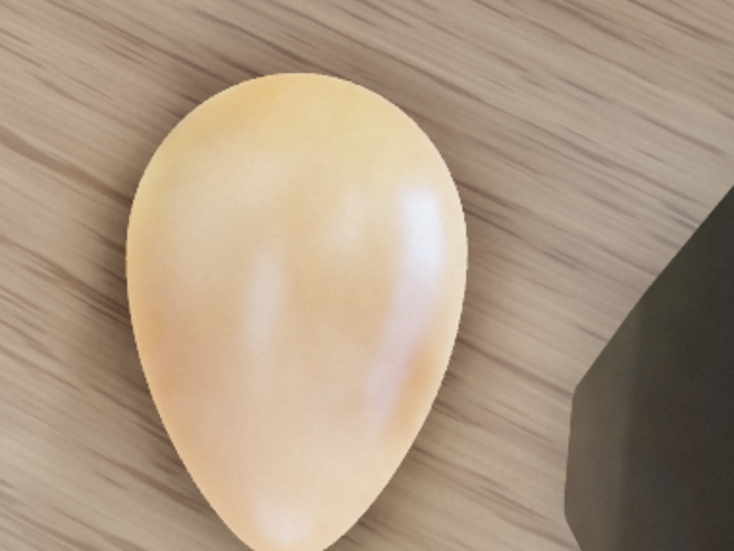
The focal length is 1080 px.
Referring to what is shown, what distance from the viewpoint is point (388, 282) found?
88mm

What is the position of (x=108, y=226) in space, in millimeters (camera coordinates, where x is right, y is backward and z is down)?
(-28, -116, -5)

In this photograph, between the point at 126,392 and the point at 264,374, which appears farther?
the point at 126,392

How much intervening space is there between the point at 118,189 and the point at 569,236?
4.9 cm

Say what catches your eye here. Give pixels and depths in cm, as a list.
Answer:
- egg (282, 318): 8.6 cm

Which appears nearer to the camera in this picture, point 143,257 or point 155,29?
point 143,257

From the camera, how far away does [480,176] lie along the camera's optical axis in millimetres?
120

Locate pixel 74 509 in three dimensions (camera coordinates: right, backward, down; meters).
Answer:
(-0.031, -0.112, 0.025)

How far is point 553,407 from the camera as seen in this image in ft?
0.39

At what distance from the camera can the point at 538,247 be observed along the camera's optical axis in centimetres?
12.0

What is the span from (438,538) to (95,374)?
0.04 meters

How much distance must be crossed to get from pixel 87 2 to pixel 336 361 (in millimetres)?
56

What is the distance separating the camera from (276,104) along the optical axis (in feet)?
0.30

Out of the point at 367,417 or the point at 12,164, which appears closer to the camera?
the point at 367,417

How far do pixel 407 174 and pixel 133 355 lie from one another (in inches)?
1.60

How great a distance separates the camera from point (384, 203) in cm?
8.8

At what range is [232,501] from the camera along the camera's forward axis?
9.4cm

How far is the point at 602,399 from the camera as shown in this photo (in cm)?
8.3
